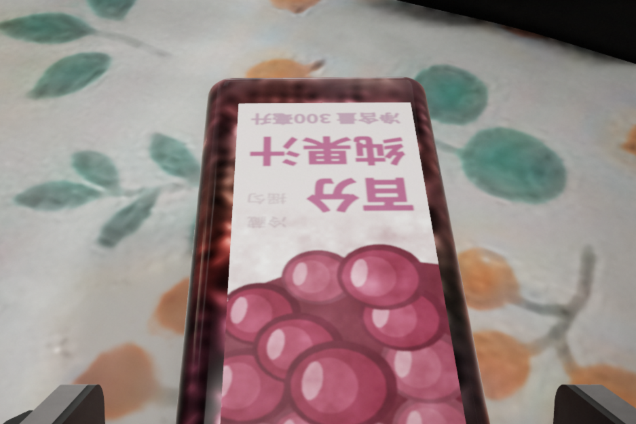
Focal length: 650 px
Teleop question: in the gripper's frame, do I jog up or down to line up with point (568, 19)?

up

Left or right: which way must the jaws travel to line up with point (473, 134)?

right

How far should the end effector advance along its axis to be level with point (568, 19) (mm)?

140 mm

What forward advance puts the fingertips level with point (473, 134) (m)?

0.110 m

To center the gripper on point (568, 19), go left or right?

right

